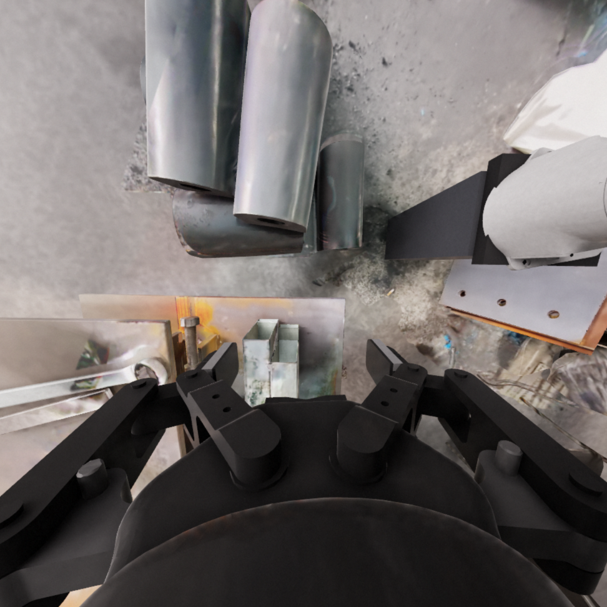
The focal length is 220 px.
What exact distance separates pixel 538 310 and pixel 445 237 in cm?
44.0

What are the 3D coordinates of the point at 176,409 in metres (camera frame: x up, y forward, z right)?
(-0.045, 0.092, -0.053)

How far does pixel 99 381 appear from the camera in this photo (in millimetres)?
250

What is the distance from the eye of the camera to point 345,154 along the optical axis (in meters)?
0.624

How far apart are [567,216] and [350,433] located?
15.60 inches

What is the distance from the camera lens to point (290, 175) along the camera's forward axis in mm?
376

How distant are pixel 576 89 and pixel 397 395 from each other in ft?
3.299

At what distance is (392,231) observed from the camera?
743 mm

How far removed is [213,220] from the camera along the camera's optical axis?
0.518m

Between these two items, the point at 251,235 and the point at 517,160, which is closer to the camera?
the point at 517,160

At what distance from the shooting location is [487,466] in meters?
0.059

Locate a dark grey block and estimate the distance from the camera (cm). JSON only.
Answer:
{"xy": [332, 218], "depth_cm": 66.5}

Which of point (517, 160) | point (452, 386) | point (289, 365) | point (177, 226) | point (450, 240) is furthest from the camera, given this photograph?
point (177, 226)

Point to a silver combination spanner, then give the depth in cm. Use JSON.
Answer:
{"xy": [4, 400], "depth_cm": 25.7}

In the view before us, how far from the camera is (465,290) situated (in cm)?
77.0

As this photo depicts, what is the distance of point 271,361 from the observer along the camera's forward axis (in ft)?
1.026

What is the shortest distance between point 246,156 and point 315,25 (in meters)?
0.211

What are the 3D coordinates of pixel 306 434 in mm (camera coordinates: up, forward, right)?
(-40, 64, 1)

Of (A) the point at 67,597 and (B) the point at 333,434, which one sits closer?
(B) the point at 333,434

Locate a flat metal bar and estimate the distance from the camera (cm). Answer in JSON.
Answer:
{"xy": [47, 416], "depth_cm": 26.1}
